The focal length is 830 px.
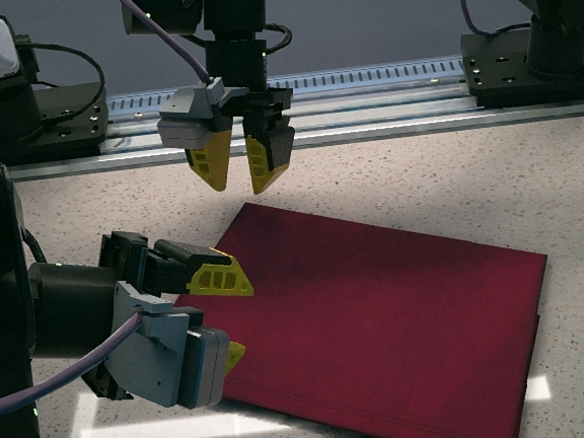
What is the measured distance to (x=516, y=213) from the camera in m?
0.80

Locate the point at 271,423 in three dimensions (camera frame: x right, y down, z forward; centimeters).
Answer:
(-1.6, 16.1, 65.4)

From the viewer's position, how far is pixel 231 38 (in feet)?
2.46

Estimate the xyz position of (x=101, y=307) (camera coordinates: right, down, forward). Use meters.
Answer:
(-0.112, 0.052, 0.489)

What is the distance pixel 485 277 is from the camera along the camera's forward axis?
72.9cm

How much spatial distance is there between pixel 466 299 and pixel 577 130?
28.8 centimetres

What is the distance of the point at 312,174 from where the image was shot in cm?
87.5

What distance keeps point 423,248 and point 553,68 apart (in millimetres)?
288

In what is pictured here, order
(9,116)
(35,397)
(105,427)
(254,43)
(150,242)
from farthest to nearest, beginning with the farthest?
(9,116) > (150,242) > (254,43) > (105,427) > (35,397)

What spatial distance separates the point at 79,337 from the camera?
48.4 centimetres

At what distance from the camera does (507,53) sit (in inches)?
37.93

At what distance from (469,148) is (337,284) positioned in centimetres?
24.4

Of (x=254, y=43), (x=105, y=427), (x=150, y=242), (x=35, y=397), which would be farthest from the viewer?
(x=150, y=242)

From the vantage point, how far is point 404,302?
0.72 m

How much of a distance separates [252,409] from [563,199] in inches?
14.68

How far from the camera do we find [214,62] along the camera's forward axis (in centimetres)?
75.4

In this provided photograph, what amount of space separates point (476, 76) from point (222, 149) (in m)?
0.32

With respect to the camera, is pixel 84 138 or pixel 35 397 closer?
pixel 35 397

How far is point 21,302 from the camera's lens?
42.5cm

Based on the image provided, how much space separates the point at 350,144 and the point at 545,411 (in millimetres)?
379

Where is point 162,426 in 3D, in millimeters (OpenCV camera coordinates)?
(-103, 165, 662)

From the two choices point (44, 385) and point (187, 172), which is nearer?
point (44, 385)

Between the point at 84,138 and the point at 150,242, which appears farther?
the point at 84,138
